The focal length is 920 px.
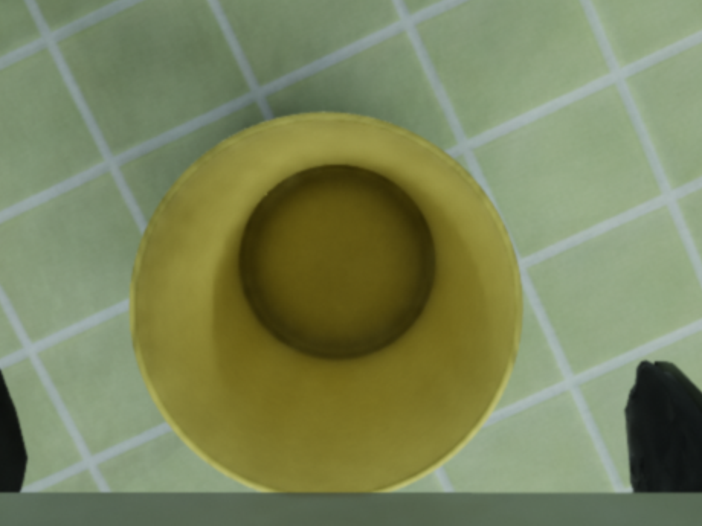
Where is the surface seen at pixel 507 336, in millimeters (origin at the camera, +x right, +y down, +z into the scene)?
(31, 14, 180)

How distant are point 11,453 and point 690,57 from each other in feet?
0.703

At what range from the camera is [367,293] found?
0.256 meters

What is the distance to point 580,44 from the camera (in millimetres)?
268

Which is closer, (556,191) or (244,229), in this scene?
(244,229)

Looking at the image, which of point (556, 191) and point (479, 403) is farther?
point (556, 191)

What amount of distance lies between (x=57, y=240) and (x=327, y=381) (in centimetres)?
9.8

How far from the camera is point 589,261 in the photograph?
276 mm

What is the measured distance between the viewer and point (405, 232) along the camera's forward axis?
9.99 inches

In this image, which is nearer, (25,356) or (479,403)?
(479,403)

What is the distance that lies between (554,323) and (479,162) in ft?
0.178

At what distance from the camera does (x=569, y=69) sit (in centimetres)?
26.9

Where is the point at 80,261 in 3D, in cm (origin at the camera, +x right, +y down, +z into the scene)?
(-8.2, 0.0, 27.9)

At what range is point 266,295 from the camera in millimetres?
257

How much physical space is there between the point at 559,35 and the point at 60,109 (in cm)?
14.8

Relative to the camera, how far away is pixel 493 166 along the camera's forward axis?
0.273m

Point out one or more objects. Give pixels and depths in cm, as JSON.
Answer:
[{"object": "yellow cup", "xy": [339, 246], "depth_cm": 25.4}]

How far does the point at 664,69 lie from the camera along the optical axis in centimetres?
26.9
